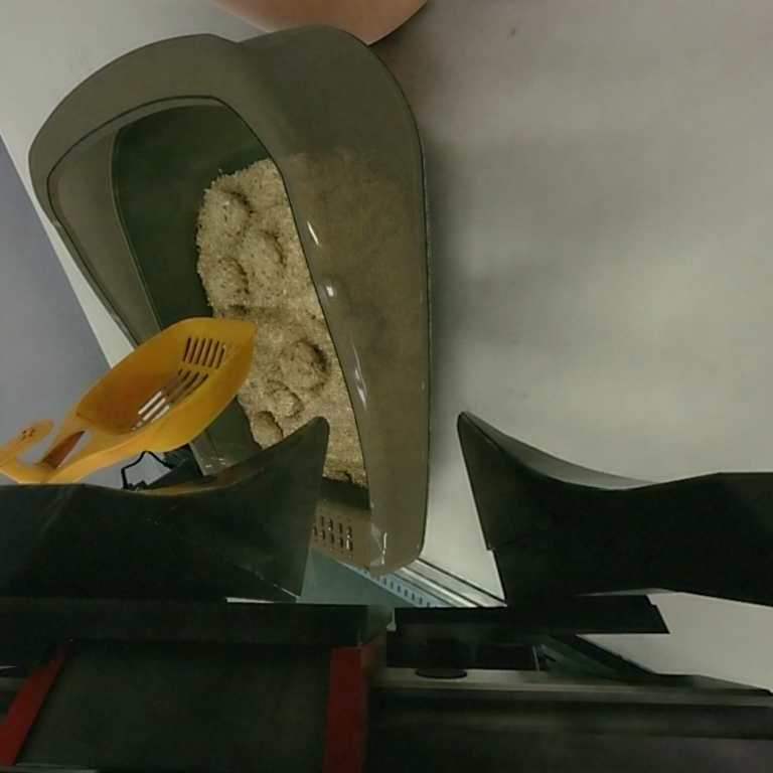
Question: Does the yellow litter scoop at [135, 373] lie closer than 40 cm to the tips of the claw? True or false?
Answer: true

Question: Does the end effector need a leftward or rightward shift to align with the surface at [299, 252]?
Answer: left

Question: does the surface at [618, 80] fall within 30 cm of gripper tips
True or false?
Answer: true

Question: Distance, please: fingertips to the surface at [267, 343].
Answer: 17.5 cm

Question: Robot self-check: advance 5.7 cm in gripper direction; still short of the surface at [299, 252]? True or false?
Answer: true

